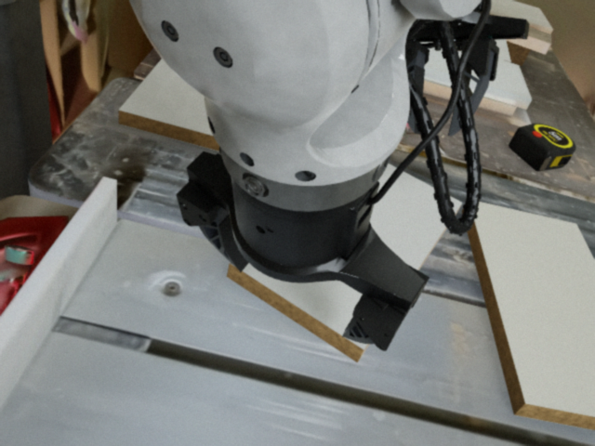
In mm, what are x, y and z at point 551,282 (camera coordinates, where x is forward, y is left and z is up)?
(487, -232, -54)

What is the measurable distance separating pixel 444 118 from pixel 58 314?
29.0 centimetres

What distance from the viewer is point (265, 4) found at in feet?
0.383

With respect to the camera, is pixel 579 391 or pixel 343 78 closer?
pixel 343 78

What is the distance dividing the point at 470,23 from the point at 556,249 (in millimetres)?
233

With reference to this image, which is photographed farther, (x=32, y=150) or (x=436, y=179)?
(x=32, y=150)

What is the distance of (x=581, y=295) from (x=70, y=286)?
43.0 centimetres

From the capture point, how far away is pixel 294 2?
0.116m

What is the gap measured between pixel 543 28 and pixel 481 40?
61.1cm

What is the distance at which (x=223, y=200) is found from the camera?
0.978 feet

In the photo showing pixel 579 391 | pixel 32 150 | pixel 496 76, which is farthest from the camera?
pixel 496 76

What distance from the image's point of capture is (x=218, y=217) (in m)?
0.327

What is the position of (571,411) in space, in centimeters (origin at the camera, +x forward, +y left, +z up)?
(38.4, -19.7, -13.5)

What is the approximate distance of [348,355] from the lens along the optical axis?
0.396 meters

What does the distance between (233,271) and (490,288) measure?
0.738 feet

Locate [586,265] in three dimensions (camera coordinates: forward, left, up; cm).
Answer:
(51.8, -28.0, -4.1)

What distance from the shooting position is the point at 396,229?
0.493m

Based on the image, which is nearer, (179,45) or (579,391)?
(179,45)

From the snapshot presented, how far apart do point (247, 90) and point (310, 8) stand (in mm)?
29

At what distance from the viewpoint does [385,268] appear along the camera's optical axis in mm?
279

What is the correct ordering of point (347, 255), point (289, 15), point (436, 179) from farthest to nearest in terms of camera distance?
point (347, 255), point (436, 179), point (289, 15)

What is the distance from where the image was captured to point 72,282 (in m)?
0.377

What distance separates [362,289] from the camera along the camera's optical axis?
0.930ft
